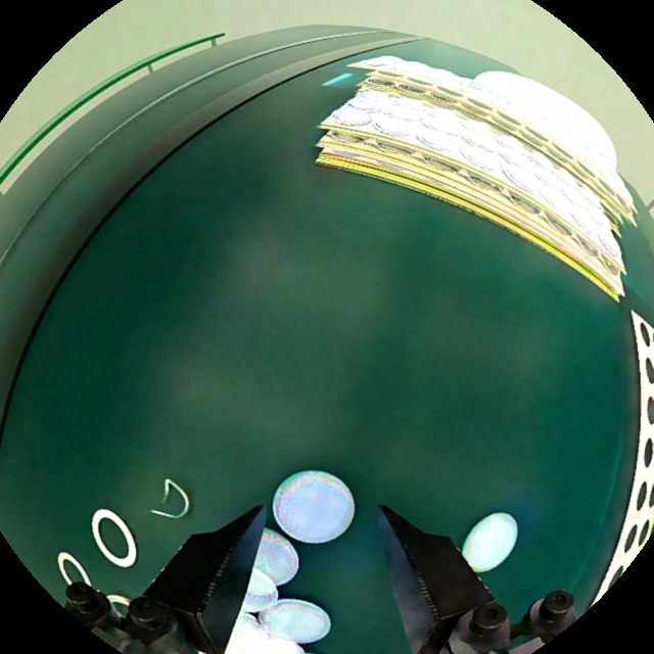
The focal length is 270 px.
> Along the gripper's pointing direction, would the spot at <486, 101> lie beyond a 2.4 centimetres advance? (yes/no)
yes
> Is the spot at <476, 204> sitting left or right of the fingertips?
right
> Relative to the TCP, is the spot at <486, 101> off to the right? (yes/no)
yes
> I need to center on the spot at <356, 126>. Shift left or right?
right
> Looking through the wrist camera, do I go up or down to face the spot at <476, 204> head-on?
up
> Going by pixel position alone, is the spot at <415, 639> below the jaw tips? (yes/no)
yes
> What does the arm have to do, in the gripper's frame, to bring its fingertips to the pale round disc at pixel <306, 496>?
0.6 centimetres left; 0.4 centimetres up; 0.5 centimetres forward
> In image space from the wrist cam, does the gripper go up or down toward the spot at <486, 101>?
up
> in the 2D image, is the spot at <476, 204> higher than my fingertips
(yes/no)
yes
